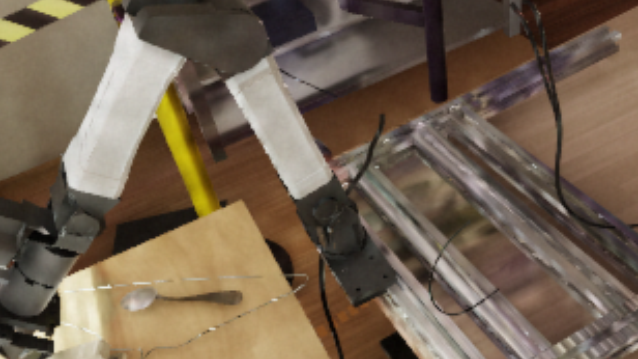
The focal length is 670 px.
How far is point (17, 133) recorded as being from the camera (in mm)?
2527

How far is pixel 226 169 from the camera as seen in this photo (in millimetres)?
2388

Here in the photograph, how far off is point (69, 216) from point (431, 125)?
62.5 cm

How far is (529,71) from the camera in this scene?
3.912 feet

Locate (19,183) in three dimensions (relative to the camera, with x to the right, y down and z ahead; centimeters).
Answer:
(-115.1, 1.7, 256.6)

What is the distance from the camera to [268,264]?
1.012 metres

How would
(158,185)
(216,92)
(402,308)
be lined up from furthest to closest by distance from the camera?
(216,92)
(158,185)
(402,308)

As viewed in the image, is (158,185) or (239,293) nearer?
(239,293)

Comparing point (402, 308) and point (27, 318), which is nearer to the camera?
point (27, 318)

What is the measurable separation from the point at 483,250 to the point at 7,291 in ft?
2.048

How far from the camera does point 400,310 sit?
888 mm

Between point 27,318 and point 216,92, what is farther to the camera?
point 216,92

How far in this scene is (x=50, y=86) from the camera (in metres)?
2.479

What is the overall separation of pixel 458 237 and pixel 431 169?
0.508 feet

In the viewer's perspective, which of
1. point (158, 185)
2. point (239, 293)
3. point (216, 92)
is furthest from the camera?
point (216, 92)

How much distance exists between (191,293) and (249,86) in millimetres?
412

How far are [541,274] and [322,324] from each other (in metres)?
0.984

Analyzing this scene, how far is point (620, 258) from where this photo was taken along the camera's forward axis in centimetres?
88.2

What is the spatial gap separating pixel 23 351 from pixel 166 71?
397 millimetres

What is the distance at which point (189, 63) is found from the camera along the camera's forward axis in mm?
2168

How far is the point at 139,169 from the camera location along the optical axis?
2.487 m

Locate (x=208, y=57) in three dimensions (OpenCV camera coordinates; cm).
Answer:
(-10.7, -11.8, 65.3)

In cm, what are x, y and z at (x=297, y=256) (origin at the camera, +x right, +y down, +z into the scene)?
(-6.6, 23.1, 201.2)
